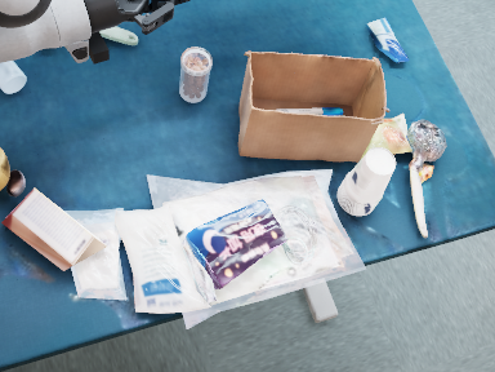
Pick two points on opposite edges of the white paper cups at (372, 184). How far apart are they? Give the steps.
Physical size ≈ 7.0 cm
Opposite edges: (352, 169), (384, 193)
Apparent size = √((384 - 352)² + (193 - 169)²) = 40 px
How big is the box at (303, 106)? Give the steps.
Physical size ≈ 26.8 cm
Opposite edges: (239, 103), (388, 111)
Apparent size = √((388 - 239)² + (111 - 103)²) = 149 px
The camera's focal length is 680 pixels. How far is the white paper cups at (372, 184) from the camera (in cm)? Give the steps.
Depth = focal length × physical size / apparent size = 680 × 7.0 / 40 = 119.0 cm
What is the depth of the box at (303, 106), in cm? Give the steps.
Depth = focal length × physical size / apparent size = 680 × 26.8 / 149 = 122.3 cm
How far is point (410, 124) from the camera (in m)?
1.360
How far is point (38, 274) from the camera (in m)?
1.097
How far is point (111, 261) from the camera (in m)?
1.118
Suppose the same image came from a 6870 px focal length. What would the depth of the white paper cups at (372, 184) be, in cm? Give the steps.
Depth = focal length × physical size / apparent size = 6870 × 7.0 / 40 = 1202.2 cm
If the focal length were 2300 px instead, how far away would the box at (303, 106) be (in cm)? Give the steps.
Depth = focal length × physical size / apparent size = 2300 × 26.8 / 149 = 413.7 cm
